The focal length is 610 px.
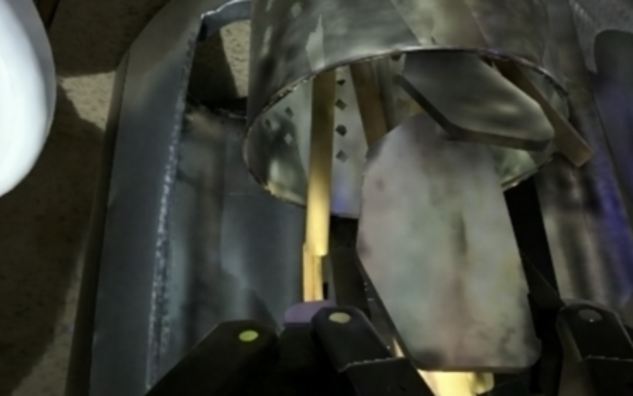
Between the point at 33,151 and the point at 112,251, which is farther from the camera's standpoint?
the point at 112,251

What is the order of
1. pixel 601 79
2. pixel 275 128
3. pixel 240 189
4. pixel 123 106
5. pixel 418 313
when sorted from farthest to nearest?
pixel 240 189, pixel 123 106, pixel 601 79, pixel 275 128, pixel 418 313

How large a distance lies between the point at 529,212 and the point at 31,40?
21.9cm

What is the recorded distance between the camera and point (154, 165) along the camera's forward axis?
34.7 centimetres

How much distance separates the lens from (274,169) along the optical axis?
0.869 feet

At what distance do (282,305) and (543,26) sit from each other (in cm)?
24.9

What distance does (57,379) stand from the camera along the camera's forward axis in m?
0.462

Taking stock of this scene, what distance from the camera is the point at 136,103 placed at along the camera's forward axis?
39.1cm

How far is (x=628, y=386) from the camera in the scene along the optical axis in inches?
3.78

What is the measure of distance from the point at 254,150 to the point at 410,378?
15.9 centimetres

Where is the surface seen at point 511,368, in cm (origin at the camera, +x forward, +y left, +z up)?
(13.3, -4.2, -3.7)

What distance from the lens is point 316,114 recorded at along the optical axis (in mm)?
263

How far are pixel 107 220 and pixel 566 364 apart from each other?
314 mm

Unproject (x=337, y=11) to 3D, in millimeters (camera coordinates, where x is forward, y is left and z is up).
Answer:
(192, -7, 58)

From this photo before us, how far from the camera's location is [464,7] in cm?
18.7

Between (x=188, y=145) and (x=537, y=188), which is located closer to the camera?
(x=537, y=188)

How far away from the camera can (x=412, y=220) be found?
0.153m
